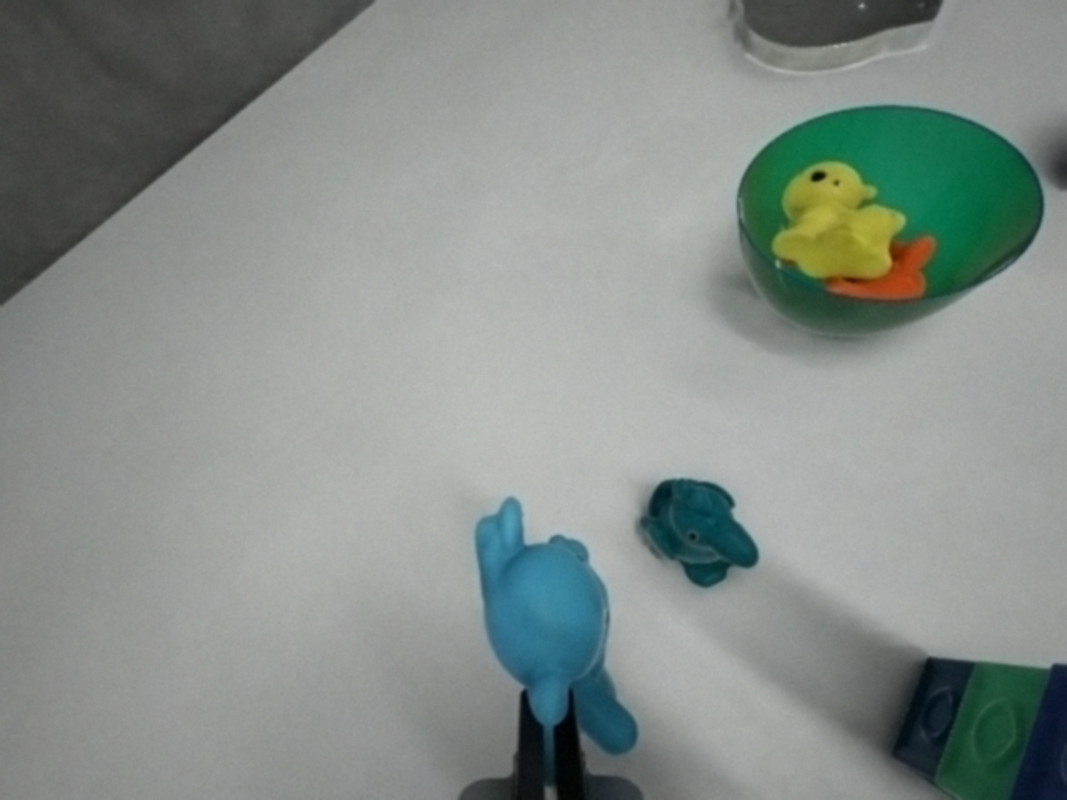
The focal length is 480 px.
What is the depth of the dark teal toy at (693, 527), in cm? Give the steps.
Actual size ~ 6.5 cm
Endpoints: (670, 480), (721, 581)
Apparent size = sqrt((721 - 670)**2 + (581 - 480)**2) = 113 px
Depth = focal length * actual size / apparent size = 480 * 6.5 / 113 = 27.6 cm
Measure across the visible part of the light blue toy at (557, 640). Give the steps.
Actual size ~ 8.2 cm
Endpoints: (502, 501), (600, 749)
Apparent size = sqrt((600 - 502)**2 + (749 - 501)**2) = 267 px
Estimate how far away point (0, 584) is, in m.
0.424
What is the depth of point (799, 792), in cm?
24.0
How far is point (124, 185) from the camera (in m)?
0.642
